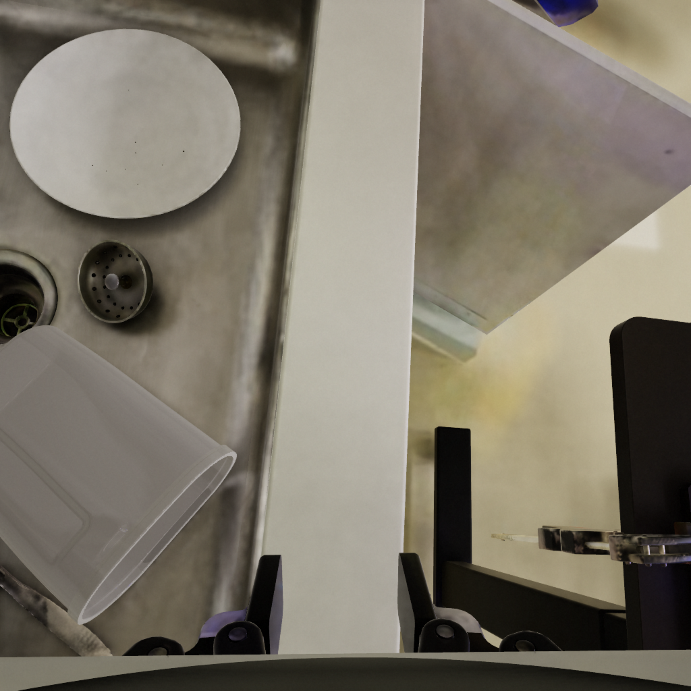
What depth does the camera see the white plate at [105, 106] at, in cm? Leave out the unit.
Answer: 61.6
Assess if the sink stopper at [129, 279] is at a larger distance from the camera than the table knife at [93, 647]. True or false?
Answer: True
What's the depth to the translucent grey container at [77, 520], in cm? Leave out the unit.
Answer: 41.9
